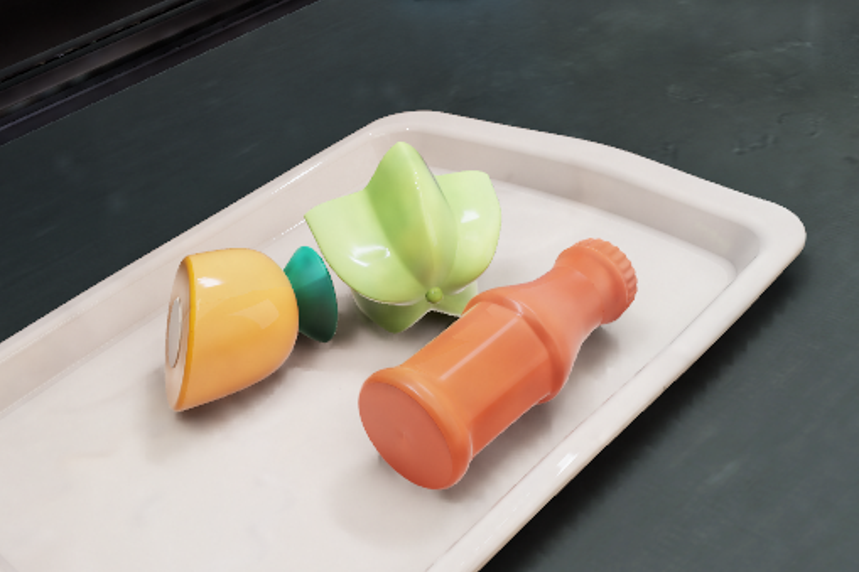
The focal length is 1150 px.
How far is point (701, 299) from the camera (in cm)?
29.3
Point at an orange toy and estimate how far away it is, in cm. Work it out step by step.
Pixel: (218, 301)
Endpoints: (165, 330), (337, 326)
Apparent size = √((337 − 165)² + (330 − 326)²) = 172 px
Real size ≈ 4.2 cm
Depth = focal length × real size / apparent size = 1150 × 4.2 / 172 = 28.1 cm
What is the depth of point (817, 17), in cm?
42.3
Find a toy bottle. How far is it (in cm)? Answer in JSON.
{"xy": [512, 365], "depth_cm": 24.7}
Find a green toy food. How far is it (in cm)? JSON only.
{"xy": [397, 270], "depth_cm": 27.9}
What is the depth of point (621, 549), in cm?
23.5
